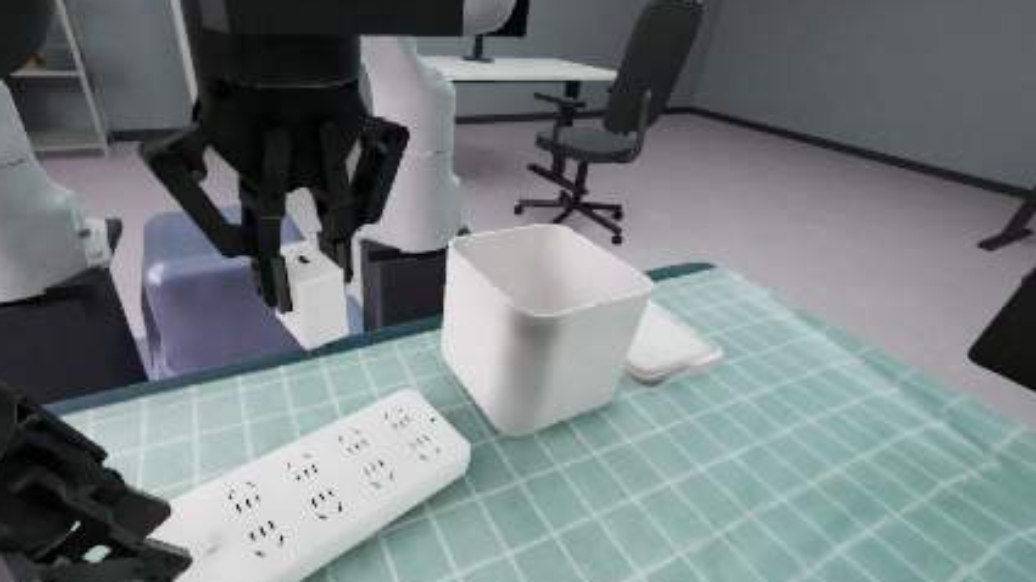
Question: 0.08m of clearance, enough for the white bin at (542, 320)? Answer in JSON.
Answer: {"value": false}

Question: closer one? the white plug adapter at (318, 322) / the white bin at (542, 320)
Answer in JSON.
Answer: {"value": "white plug adapter"}

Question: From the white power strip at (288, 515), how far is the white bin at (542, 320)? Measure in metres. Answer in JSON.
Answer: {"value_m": 0.223}

